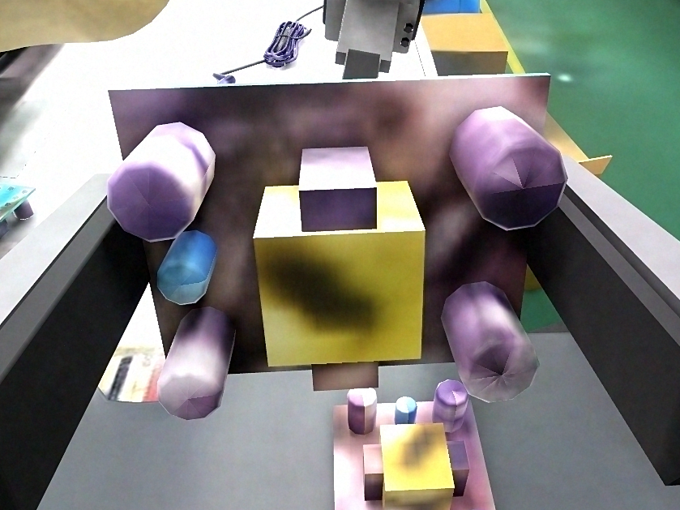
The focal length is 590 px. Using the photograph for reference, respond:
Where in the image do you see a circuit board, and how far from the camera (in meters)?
[340,225], 0.062 meters

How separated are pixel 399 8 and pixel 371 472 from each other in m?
0.181

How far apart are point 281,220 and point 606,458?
0.472ft

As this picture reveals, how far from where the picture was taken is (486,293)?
79 millimetres

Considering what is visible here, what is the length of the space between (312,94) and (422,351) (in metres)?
0.041

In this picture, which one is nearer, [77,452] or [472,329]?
[472,329]

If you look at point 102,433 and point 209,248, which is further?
point 102,433

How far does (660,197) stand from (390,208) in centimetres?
180.7

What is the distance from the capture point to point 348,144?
0.239ft

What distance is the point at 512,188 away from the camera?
0.197ft

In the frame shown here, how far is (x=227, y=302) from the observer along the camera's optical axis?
83 mm

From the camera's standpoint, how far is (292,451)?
17.1 centimetres

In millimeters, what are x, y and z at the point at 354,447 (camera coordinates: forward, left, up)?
(167, -4, -55)

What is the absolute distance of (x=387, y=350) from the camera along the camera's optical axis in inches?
2.72

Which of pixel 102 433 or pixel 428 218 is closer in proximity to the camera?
pixel 428 218

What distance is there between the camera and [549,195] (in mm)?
60

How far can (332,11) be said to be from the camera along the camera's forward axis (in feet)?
0.806

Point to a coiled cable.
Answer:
[278,46]

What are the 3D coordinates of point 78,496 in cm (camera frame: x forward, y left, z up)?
(16.3, 7.2, -6.6)
